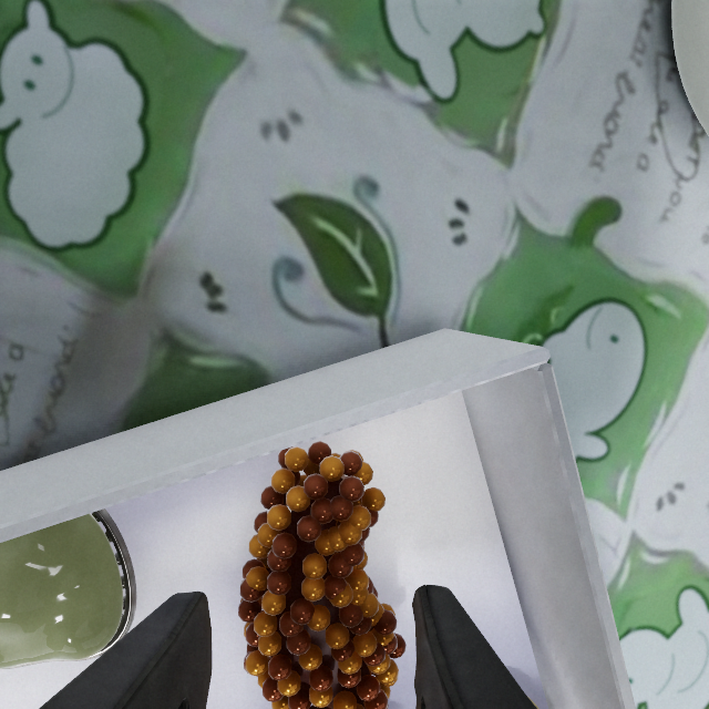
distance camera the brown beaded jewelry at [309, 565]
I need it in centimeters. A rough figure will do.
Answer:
10 centimeters
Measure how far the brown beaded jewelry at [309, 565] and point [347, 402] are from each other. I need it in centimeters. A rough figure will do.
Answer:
4 centimeters
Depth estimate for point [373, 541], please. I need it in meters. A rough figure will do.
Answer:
0.11 meters
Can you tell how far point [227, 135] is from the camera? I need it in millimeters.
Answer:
106 millimeters
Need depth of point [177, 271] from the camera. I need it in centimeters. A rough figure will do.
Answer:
11 centimeters
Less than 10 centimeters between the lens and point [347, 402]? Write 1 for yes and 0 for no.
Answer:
1
